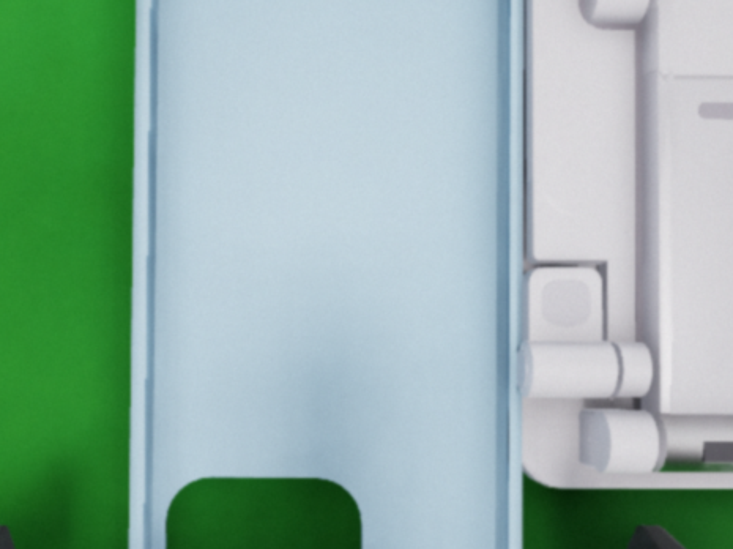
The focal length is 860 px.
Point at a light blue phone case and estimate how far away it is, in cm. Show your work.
Location: (257, 221)
Opposite edges: (131, 357), (516, 359)
Size in pixels = √((516 - 131)² + (359 - 357)²) = 385 px
Actual size ≈ 7.4 cm
Depth = focal length × actual size / size in pixels = 860 × 7.4 / 385 = 16.5 cm
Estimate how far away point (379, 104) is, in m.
0.171
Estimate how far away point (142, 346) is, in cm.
16.1
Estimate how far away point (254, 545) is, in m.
0.171
